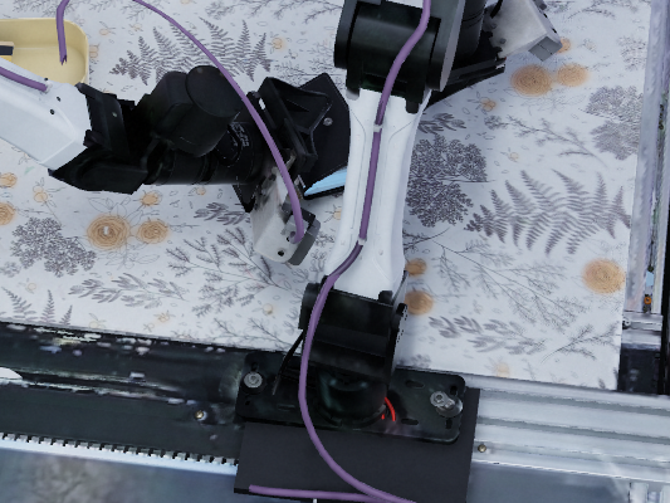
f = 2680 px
What's the depth of pixel (575,182) in this frame?
Options: 15.0 ft | 26.8 ft | 4.7 ft | 8.4 ft
=> 8.4 ft
How far would I have to move to get from pixel (549,52) to pixel (541,392) in a straight line?
Options: 1.1 ft | 0.7 ft | 1.9 ft
=> 1.1 ft
Could you estimate how far pixel (549,52) is from the camera?
Options: 62.0 ft | 16.3 ft | 31.8 ft | 8.4 ft
=> 8.4 ft
How far is pixel (541,392) from me, looking through this camera?
Options: 17.1 ft | 79.4 ft | 36.9 ft | 8.0 ft
=> 8.0 ft
Find the distance between pixel (587,362) and the camera.
Options: 4.1 ft | 8.0 ft
=> 8.0 ft
Depth reading at pixel (585,377)?
Options: 12.4 ft | 8.0 ft | 19.1 ft
=> 8.0 ft
Give me the depth of pixel (582,67).
Options: 5.4 ft | 8.7 ft
=> 8.7 ft
